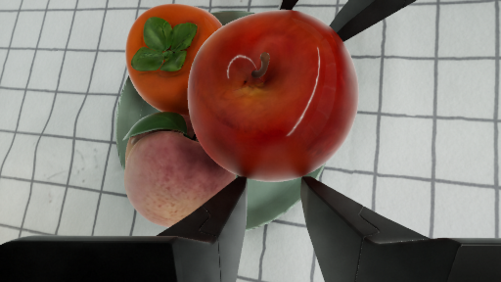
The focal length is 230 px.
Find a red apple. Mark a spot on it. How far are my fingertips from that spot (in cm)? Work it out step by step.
Where the fingertips would meet: pixel (273, 187), depth ≈ 10.8 cm
Red apple: pixel (244, 102), depth ≈ 8.4 cm
Ahead = object depth − fingertip depth = 8.4 − 10.8 = -2.4 cm
Right of the fingertips ≈ -1.3 cm
Down from the fingertips ≈ -3.6 cm
Distance = √(ahead² + right² + down²) = √((-2.4)² + (-1.3)² + (-3.6)²) = 4.5 cm
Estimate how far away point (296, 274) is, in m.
0.178
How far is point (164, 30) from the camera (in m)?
0.161
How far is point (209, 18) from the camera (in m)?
0.162
